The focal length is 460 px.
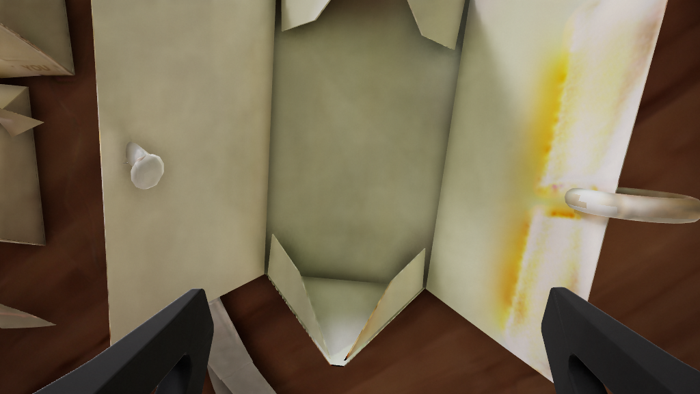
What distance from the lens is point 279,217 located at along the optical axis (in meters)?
0.204

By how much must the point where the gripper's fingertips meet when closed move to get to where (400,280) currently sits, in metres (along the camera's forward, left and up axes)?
(0.072, -0.014, -0.007)

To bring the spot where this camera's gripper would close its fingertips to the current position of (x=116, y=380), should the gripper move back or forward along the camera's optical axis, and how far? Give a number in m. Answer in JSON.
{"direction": "back", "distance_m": 0.038}

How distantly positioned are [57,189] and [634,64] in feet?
0.760

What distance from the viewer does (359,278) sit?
21.2 centimetres

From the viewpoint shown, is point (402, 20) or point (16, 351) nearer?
point (402, 20)

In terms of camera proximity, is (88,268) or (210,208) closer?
(210,208)

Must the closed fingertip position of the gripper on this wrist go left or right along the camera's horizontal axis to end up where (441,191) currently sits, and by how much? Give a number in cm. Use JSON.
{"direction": "right", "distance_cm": 3.4}

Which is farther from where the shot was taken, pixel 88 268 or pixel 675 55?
pixel 88 268

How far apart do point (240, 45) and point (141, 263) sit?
84 millimetres

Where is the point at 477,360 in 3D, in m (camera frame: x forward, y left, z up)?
(0.223, -0.062, -0.080)

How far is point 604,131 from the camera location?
0.132 metres

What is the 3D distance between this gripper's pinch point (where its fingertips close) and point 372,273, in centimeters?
10.1

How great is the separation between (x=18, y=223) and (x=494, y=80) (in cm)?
20.8

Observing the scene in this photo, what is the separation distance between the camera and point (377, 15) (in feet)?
0.591

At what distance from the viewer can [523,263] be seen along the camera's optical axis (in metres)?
0.161

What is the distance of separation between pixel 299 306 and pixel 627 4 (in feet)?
0.468

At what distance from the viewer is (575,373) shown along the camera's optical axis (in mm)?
96

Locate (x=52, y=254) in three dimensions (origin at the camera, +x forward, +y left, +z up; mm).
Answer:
(220, 143, -27)

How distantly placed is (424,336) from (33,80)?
0.210 meters

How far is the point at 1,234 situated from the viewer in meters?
0.191

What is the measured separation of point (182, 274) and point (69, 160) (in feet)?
0.291

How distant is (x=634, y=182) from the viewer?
19.5 cm

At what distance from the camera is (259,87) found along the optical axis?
0.182 meters

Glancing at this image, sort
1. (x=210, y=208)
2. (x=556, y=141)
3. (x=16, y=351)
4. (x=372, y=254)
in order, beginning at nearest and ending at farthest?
(x=556, y=141) < (x=210, y=208) < (x=372, y=254) < (x=16, y=351)

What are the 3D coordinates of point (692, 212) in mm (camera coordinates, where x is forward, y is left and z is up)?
(125, -94, -4)

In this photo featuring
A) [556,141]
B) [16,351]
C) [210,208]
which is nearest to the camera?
[556,141]
